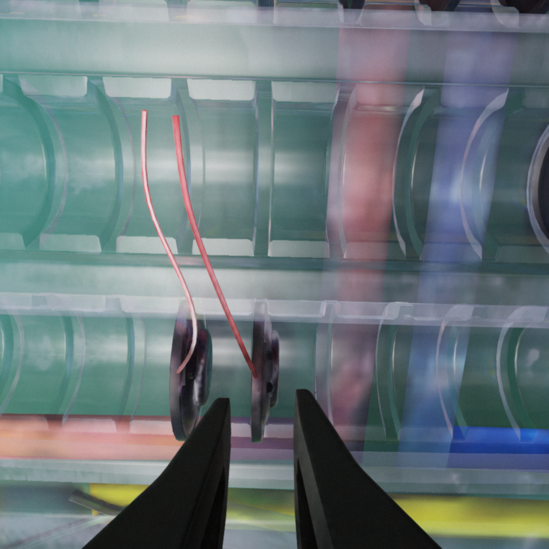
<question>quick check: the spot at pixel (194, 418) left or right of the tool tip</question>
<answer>Left.</answer>
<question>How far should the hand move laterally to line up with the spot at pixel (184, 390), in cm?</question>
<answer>Left by 2.0cm.</answer>
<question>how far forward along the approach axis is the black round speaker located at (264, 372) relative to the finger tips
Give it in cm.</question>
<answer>Roughly 1.0cm.</answer>
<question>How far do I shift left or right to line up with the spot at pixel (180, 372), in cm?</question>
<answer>Left by 2.0cm.</answer>
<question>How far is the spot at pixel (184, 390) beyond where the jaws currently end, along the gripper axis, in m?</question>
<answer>Roughly 0.009m.</answer>
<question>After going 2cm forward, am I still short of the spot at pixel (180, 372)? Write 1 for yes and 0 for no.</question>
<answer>0</answer>
